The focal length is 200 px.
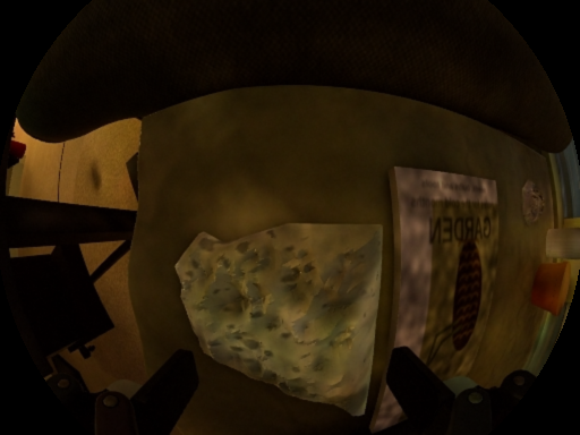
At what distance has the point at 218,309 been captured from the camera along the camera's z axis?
0.343ft

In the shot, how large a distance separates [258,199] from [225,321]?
2.93 inches

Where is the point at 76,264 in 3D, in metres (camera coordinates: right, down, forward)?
(-0.888, 0.195, 0.488)

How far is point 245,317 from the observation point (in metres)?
0.100

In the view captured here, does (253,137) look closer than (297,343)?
No

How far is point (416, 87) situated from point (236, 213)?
17.3 centimetres

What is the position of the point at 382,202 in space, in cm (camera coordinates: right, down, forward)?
(5.9, -1.0, 12.0)

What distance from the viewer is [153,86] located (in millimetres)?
118

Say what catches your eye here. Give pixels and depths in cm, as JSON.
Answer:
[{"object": "crumpled off-white sheet", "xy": [298, 323], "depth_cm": 9.1}]

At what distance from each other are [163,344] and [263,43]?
9.07 inches

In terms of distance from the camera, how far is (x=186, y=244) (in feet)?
0.392

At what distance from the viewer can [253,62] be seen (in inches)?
4.52

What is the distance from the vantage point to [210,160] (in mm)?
123

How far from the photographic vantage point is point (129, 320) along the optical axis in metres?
0.690

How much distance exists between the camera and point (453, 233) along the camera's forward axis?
10.9 centimetres

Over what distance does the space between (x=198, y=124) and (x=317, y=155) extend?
87mm

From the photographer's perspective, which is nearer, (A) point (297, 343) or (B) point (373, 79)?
(A) point (297, 343)

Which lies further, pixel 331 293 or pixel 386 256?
pixel 386 256
